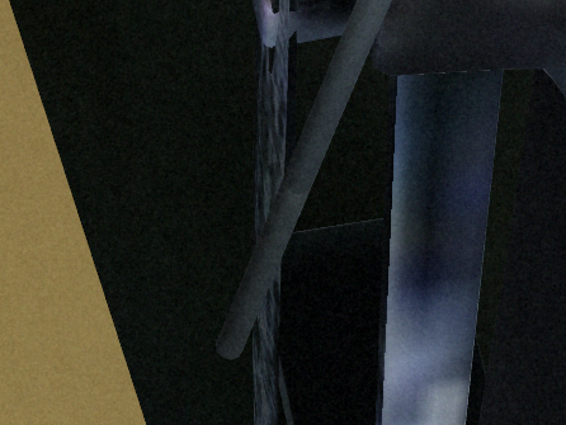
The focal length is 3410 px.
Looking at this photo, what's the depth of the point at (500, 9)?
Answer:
517 millimeters.
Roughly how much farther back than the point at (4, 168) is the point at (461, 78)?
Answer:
117 millimeters.
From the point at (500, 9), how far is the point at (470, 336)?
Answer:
124 millimeters.
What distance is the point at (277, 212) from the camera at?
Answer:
525 millimeters.
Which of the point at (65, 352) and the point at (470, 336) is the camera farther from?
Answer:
The point at (470, 336).
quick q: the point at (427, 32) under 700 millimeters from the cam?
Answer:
Yes.
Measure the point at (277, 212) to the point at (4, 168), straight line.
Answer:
100 millimeters.
